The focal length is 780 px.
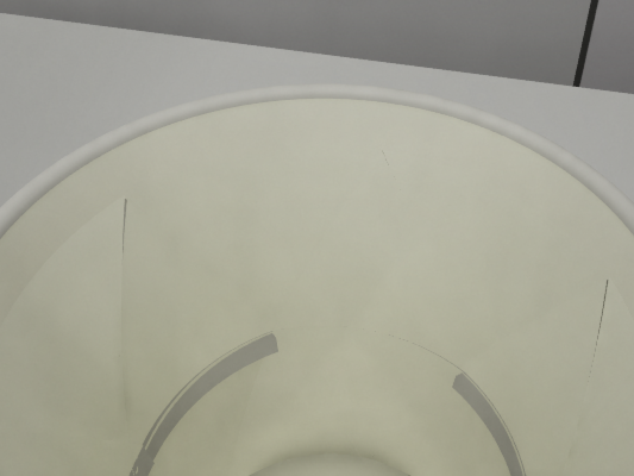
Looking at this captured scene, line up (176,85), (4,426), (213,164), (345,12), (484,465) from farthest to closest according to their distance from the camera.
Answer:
(345,12), (176,85), (484,465), (213,164), (4,426)

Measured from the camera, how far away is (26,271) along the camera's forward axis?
8.5 centimetres

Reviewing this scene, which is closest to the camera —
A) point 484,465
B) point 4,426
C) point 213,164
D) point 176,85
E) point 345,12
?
point 4,426

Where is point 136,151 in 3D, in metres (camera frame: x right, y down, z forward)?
(-0.022, -0.010, 0.094)

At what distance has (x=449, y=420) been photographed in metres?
0.125

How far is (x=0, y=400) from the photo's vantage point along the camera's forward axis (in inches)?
3.12

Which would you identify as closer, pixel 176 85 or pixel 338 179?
pixel 338 179

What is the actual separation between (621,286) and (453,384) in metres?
0.043

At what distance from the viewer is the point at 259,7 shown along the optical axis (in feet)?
1.318

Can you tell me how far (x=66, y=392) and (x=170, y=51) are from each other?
11.76 inches

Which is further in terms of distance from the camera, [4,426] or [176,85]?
[176,85]

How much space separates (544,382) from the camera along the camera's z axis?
0.322ft

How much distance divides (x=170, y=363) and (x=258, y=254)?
0.020m

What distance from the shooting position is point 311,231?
11.1cm

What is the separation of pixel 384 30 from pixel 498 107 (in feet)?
0.315

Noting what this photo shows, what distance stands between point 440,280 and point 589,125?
235 mm

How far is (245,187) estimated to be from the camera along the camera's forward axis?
0.342 feet

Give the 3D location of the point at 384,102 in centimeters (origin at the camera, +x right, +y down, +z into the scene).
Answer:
(0.8, -1.7, 9.7)

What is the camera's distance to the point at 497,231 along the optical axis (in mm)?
98

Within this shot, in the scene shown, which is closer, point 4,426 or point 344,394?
point 4,426

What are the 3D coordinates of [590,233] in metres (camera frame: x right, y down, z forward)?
(0.030, 0.000, 0.085)

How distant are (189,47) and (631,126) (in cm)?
20.3

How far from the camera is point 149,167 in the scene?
0.096 metres
